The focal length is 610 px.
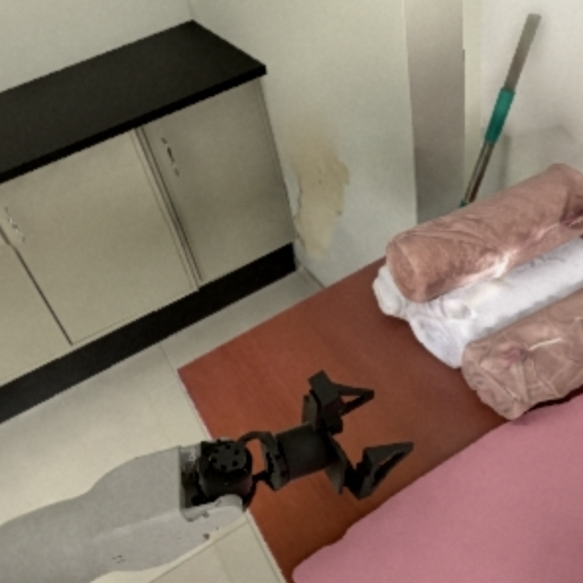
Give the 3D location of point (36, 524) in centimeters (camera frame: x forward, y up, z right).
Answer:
(71.1, -26.3, -29.3)

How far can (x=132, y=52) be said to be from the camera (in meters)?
2.015

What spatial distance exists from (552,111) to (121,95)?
1228 millimetres

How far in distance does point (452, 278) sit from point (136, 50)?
1579mm

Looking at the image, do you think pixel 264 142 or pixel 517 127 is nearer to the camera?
pixel 517 127

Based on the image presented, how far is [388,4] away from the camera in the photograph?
1063 mm

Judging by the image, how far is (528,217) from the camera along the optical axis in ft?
2.998

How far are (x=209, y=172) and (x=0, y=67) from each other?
32.14 inches

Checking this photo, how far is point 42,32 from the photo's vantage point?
1958mm

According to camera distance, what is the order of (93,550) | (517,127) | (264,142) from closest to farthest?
(93,550) < (517,127) < (264,142)

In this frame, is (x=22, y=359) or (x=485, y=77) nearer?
(x=485, y=77)

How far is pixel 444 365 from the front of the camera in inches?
38.84

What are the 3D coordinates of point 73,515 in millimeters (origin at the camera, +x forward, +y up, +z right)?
(706, -250, -248)

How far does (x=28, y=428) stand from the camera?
211.0 centimetres

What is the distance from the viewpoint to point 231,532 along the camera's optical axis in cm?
171.9

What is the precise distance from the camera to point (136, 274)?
77.72 inches

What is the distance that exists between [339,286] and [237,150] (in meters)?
0.903
